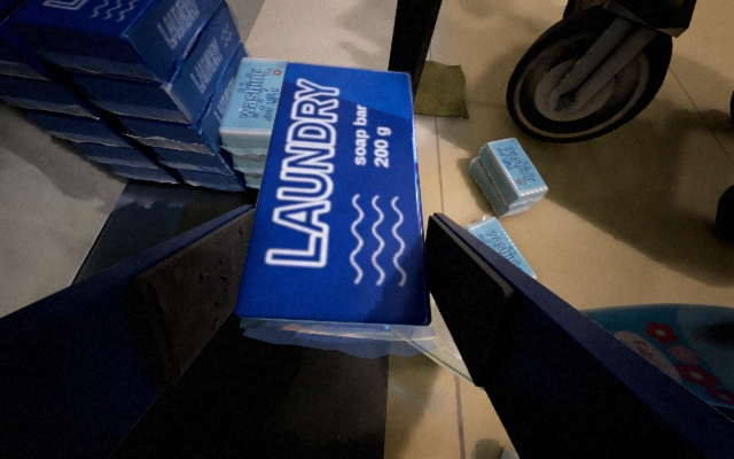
the point at (x=234, y=249) depth from viewpoint: 7.0 centimetres
more distant: the dark blue pack @ (x=312, y=281) or the light blue pack @ (x=516, y=184): The light blue pack
estimated 3D distance, the light blue pack @ (x=516, y=184) to the dark blue pack @ (x=312, y=281): 33.8 centimetres
the point at (x=623, y=390) depth value: 2.5 centimetres
